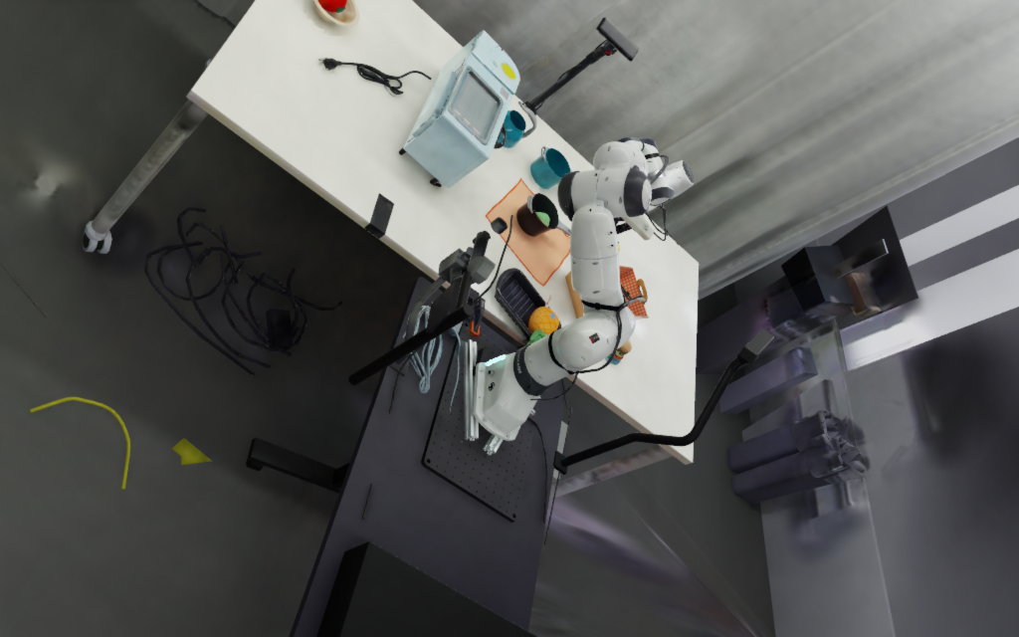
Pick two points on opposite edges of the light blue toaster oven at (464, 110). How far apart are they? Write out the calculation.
Physical span ≈ 23.9 cm
Edges: (430, 92), (505, 132)
Span in pixels = sqrt((505 - 430)^2 + (132 - 92)^2) = 85 px
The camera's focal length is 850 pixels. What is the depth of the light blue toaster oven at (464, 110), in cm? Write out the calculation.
Depth = focal length * physical span / span in pixels = 850 * 23.9 / 85 = 239.0 cm
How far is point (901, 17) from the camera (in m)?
2.564
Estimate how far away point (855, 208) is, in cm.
319.5
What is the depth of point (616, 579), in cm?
346.6
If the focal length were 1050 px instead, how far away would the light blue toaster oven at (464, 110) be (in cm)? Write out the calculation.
Depth = focal length * physical span / span in pixels = 1050 * 23.9 / 85 = 295.2 cm
